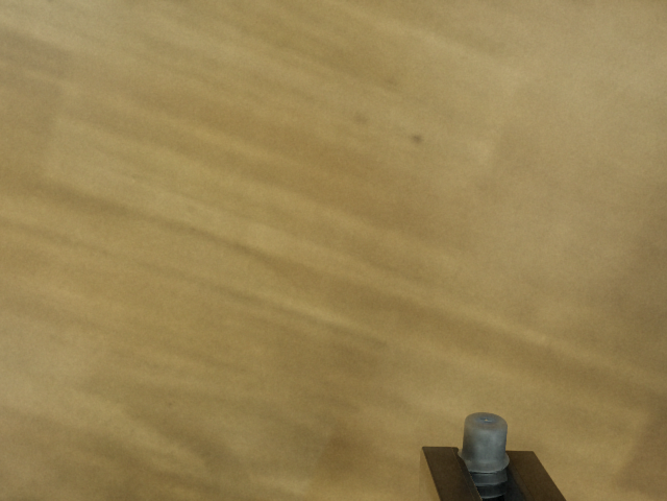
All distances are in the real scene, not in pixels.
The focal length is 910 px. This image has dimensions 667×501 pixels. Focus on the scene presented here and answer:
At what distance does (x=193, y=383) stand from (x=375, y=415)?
0.138 feet

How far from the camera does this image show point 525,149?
0.189 m

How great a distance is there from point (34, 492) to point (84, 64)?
10.1 cm

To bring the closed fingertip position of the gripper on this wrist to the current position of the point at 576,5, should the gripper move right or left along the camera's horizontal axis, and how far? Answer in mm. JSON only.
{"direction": "right", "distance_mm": 22}

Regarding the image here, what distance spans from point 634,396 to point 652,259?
0.033 m

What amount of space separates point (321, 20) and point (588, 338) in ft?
0.298

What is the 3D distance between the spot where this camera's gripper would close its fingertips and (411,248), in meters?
0.054

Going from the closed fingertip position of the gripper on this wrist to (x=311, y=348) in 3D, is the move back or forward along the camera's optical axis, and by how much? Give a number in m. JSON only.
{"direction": "forward", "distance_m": 0.033}

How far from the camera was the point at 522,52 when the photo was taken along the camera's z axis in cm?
18.2

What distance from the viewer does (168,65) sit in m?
0.180

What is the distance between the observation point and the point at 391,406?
208mm

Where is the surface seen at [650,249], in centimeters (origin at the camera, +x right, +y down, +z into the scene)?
(6.8, 0.0, 19.7)

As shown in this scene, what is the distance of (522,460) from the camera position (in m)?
0.162

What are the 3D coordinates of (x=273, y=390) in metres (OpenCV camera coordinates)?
(-0.013, 0.032, 0.205)

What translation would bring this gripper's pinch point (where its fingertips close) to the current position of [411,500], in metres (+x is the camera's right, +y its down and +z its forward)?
(-0.008, 0.013, 0.047)

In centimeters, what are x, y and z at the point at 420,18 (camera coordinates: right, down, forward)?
(1.7, -4.5, 17.9)

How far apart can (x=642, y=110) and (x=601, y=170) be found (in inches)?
0.57

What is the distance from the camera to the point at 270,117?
18.5 centimetres

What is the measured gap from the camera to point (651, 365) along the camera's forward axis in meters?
0.206

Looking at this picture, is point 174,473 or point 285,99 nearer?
point 285,99

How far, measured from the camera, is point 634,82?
0.185 m

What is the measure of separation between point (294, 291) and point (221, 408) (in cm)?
3.3

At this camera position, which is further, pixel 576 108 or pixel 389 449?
pixel 389 449

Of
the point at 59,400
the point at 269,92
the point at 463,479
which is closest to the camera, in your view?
the point at 463,479

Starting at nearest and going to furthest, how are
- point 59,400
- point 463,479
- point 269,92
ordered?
point 463,479 → point 269,92 → point 59,400

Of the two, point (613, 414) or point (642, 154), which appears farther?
point (613, 414)

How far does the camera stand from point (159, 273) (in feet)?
0.640
